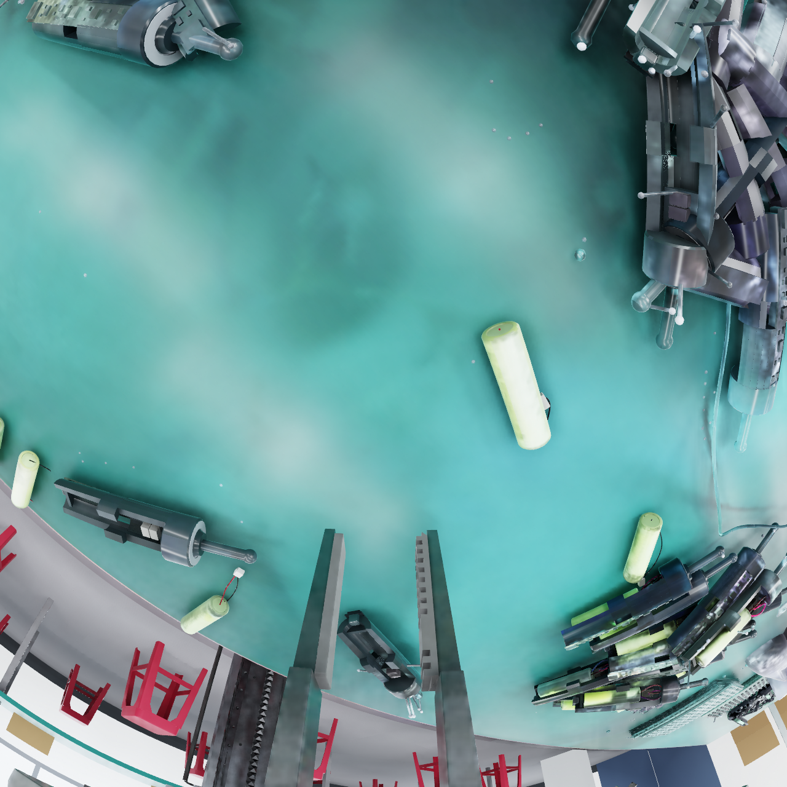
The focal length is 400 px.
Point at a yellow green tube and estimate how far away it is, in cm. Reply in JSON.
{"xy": [513, 379], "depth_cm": 14.0}
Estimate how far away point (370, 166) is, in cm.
12.1
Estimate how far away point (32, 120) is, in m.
0.097
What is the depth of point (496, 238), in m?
0.132
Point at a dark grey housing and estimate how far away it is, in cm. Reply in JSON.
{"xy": [91, 508], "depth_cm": 17.9}
